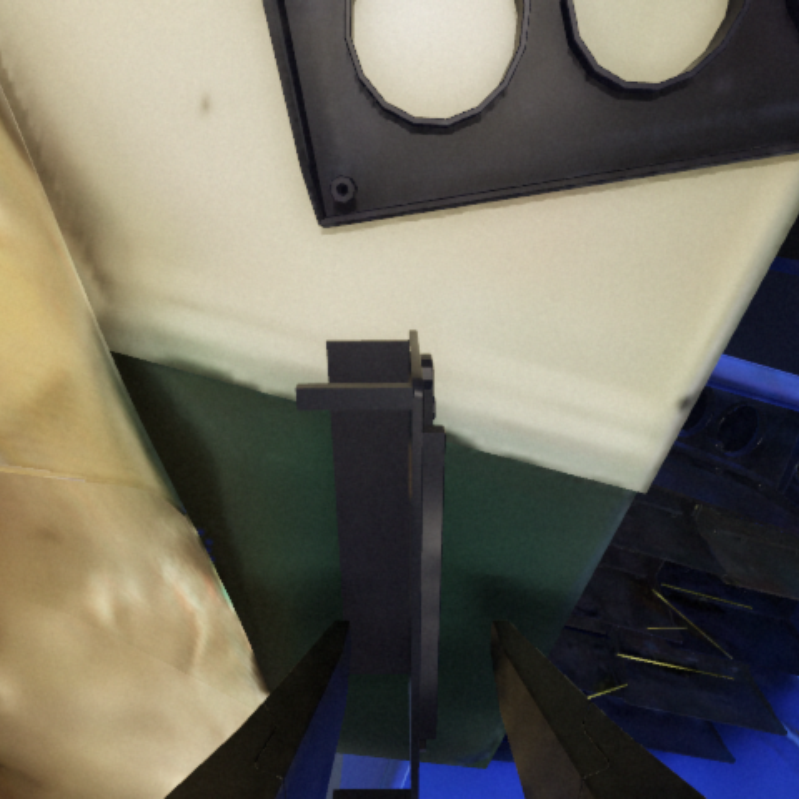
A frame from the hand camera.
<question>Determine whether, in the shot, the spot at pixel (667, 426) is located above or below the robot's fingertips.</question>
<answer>In the shot, the spot at pixel (667, 426) is above the robot's fingertips.</answer>
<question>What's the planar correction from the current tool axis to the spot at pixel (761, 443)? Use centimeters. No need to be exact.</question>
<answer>The in-plane displacement from the gripper axis to the spot at pixel (761, 443) amounts to 26 cm right and 7 cm down.</answer>
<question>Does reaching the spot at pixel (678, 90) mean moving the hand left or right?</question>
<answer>The spot at pixel (678, 90)? right.</answer>
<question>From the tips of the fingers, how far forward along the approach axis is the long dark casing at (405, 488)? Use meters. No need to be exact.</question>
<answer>About 0.04 m.</answer>
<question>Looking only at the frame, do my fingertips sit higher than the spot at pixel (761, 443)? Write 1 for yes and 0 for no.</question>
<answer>0.</answer>
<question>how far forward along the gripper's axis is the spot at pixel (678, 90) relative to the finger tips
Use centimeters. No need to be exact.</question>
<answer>The spot at pixel (678, 90): 4 cm.</answer>
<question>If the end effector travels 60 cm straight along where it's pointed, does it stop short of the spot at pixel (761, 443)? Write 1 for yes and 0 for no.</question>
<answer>0</answer>
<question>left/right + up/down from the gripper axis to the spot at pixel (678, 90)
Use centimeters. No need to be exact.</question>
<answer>The gripper should go 6 cm right and 13 cm up.</answer>
